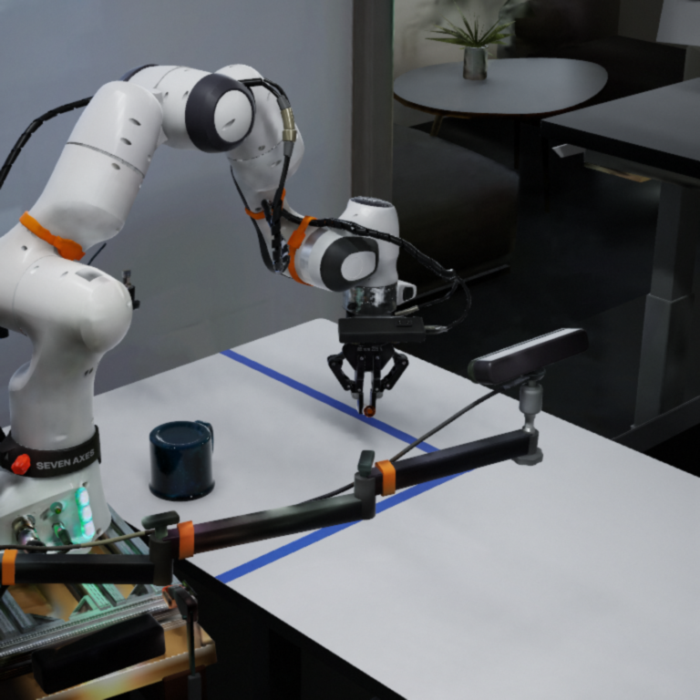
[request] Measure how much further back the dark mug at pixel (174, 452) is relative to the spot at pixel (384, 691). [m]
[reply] 0.39 m
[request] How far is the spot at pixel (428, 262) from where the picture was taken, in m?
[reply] 2.29 m
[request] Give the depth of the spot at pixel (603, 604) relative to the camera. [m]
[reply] 2.13 m
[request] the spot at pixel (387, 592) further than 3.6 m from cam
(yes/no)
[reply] no
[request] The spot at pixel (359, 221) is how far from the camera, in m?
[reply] 2.36 m
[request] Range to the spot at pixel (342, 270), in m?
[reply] 2.32 m
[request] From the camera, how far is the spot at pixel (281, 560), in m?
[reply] 2.22 m
